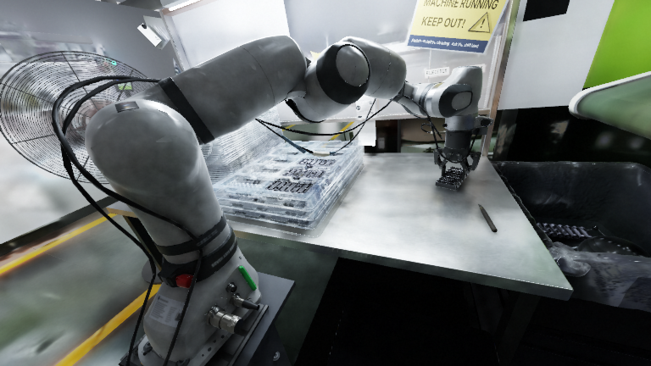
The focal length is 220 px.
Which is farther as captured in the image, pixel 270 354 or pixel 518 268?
pixel 270 354

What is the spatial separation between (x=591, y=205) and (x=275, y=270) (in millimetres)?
1626

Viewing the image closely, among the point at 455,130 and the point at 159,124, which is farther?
the point at 455,130

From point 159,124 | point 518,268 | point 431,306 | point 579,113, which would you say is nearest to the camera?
point 159,124

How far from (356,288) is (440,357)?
752 mm

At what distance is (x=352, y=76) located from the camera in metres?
0.36

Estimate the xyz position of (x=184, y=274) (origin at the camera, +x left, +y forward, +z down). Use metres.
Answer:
(0.229, 0.354, 0.148)

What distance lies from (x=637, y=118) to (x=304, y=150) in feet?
2.61

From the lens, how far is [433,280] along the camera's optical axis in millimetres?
1271

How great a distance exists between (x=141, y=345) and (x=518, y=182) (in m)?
1.29

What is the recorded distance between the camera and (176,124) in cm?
24.5

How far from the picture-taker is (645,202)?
2.379ft

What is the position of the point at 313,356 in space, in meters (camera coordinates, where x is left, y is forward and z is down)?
(0.057, 1.015, 0.806)

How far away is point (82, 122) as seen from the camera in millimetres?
1107

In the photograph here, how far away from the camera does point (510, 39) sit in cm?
75.3

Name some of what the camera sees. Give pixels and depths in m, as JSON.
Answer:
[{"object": "fan", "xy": [47, 82], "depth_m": 1.041}, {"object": "clear plastic tray", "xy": [253, 180], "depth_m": 0.782}]

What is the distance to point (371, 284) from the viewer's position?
1307 mm

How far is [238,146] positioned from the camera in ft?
2.88
